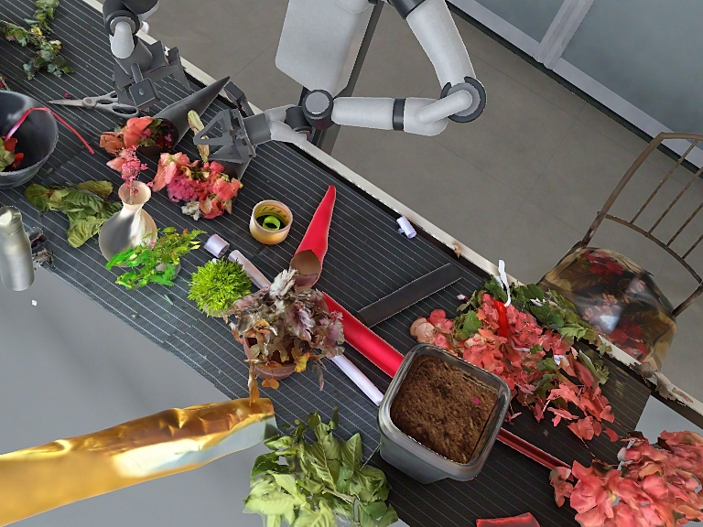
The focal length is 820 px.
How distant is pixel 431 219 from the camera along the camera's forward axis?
3.05m

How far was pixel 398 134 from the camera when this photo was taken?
10.682 ft

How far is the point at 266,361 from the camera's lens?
148.4cm

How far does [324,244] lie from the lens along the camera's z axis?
5.732ft

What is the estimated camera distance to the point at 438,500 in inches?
60.88

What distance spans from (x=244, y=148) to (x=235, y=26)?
1917mm

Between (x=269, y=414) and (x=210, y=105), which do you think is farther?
(x=210, y=105)

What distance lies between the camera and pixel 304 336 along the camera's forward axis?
146.4 cm

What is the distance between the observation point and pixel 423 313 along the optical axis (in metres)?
1.78

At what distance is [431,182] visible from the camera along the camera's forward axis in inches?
124.22

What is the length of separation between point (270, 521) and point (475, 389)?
0.44 metres

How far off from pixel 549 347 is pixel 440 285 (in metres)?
0.28

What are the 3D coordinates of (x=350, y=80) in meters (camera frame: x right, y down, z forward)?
(-0.003, -0.464, 2.080)

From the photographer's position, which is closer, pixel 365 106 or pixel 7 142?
pixel 365 106

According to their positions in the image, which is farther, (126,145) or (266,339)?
(126,145)

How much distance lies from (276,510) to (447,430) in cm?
33.2

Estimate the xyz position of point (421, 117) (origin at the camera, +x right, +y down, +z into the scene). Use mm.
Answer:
(133, -276, 1546)

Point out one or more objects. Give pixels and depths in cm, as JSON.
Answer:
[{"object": "gold foil wrapping paper", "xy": [70, 462], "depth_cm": 130.9}, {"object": "steel thermos bottle", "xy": [23, 277], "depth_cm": 153.6}, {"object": "metal chair", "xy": [611, 294], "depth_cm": 239.5}]
